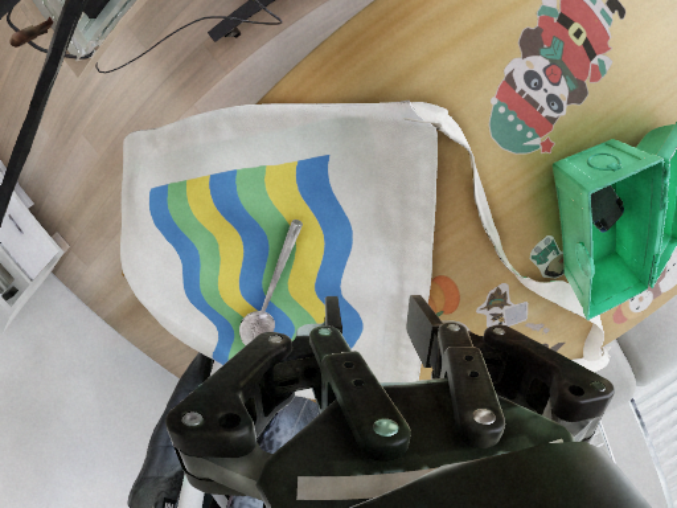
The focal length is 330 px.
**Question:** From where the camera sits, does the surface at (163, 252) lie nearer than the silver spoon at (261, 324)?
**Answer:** yes

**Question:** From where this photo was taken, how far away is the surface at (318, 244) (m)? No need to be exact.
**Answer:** 0.26 m

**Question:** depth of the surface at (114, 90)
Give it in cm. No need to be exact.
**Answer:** 101 cm

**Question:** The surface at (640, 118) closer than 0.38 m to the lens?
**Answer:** yes

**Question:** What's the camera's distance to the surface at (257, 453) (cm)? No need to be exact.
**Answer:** 7 cm

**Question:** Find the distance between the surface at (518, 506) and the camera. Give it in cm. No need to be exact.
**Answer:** 3 cm

